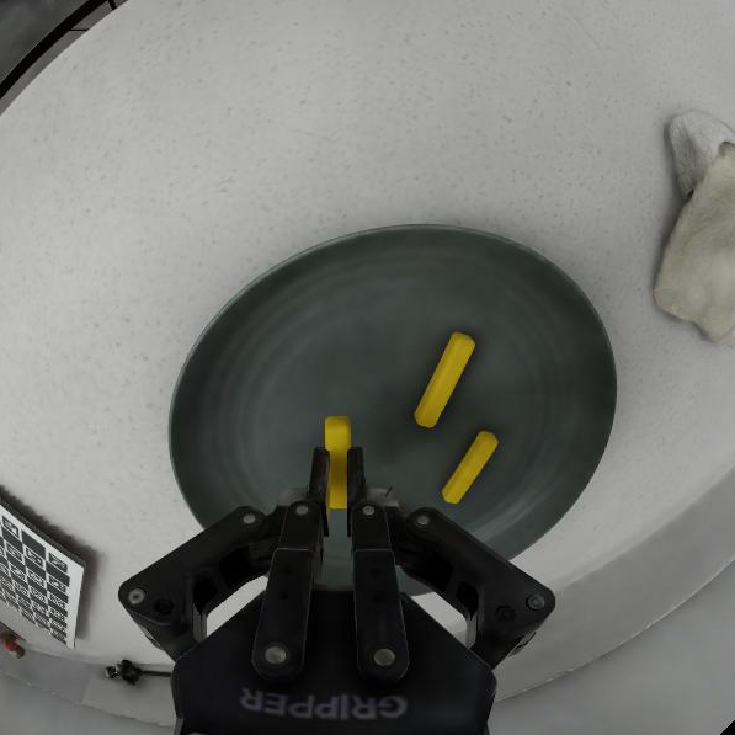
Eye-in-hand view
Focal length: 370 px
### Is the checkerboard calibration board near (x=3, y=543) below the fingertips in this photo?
yes

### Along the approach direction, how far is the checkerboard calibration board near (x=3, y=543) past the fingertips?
0.011 m

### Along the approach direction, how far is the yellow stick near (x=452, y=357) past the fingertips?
0.026 m

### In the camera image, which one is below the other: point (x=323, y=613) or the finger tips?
point (x=323, y=613)

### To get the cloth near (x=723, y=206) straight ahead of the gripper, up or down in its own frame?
up

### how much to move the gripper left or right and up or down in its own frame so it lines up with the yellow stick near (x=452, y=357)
0.055 m right, then 0.042 m up

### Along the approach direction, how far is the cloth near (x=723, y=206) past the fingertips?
0.009 m

